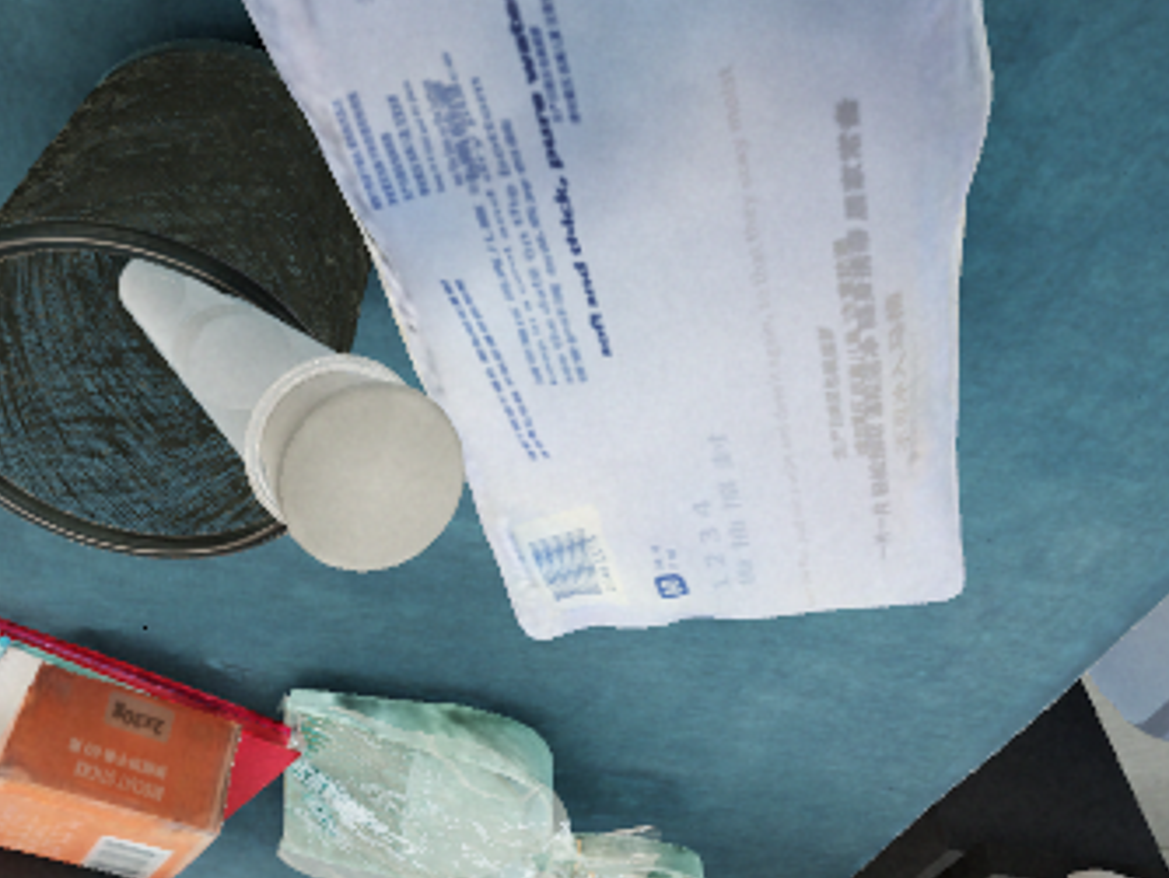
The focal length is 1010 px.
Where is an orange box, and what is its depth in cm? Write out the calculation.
Position in the image: (141, 750)
Opposite edges: (75, 863), (127, 689)
Apparent span = sqrt((127 - 75)^2 + (863 - 689)^2) = 182 px
Physical span ≈ 7.6 cm
Distance = focal length * physical span / apparent span = 1010 * 7.6 / 182 = 42.2 cm
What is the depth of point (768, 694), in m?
0.441
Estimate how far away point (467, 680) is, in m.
0.441
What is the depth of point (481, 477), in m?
0.214
